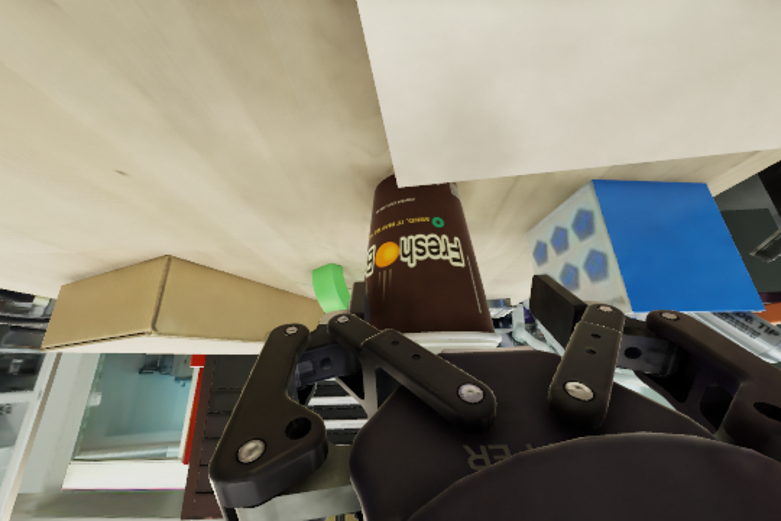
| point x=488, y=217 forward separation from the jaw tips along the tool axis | 3.9 inches |
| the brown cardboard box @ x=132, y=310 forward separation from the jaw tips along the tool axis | 4.5 inches |
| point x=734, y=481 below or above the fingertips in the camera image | Below |
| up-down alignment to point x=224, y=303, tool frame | Down: 4.0 inches |
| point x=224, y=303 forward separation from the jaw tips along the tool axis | 6.8 inches |
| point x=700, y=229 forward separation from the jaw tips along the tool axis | 1.5 inches |
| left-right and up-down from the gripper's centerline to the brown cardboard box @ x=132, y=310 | Left: 11.6 inches, down: 3.2 inches |
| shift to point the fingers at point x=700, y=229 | Right: 7.0 inches, up: 0.9 inches |
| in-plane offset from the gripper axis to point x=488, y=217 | Right: 2.2 inches, up: 0.7 inches |
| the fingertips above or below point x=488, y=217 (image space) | Below |
